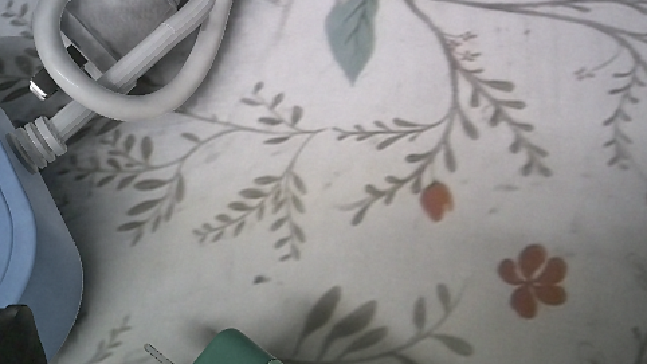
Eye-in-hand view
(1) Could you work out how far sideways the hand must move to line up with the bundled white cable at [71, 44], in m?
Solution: Left 0.089 meters.
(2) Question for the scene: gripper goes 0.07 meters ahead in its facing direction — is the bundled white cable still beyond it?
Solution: Yes.
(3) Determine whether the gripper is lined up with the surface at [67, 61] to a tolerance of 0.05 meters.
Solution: No.
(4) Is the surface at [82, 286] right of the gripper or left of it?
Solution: Left.
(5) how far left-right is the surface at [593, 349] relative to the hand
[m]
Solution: Right 0.041 meters.
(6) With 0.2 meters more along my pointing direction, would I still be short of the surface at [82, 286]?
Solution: No.
